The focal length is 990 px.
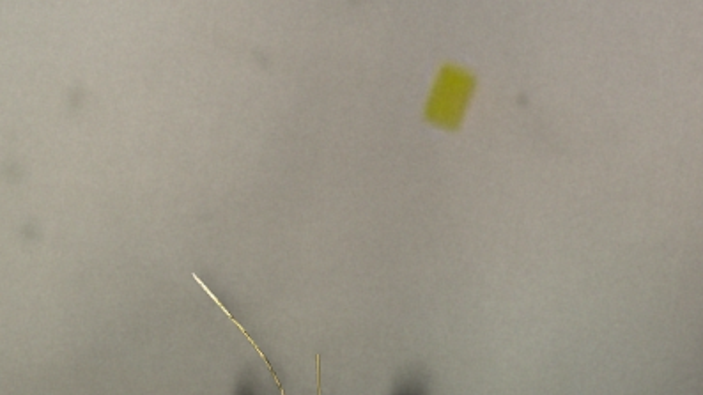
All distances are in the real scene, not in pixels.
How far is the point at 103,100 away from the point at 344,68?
1.81 inches

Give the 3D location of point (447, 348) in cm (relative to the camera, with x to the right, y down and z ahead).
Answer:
(1.7, 2.7, 18.2)

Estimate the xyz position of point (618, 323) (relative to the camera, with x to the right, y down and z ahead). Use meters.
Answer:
(0.049, 0.023, 0.184)

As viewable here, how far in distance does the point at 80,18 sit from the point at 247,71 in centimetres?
3.4

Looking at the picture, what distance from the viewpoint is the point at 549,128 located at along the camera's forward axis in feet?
0.621

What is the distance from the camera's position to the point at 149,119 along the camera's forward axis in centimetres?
18.7

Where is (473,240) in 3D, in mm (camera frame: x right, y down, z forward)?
(23, 8, 185)

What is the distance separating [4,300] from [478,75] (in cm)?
9.8

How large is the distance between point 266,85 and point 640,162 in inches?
2.83

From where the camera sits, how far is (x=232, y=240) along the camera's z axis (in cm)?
18.3

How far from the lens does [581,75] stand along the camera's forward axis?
0.627ft

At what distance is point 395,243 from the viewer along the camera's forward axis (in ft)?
0.605

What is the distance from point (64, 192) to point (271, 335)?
0.154 ft

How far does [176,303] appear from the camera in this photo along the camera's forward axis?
181mm

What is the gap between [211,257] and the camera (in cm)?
18.3

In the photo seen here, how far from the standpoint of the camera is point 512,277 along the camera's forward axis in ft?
0.604

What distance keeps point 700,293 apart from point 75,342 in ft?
0.378

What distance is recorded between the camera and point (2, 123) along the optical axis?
7.30 inches
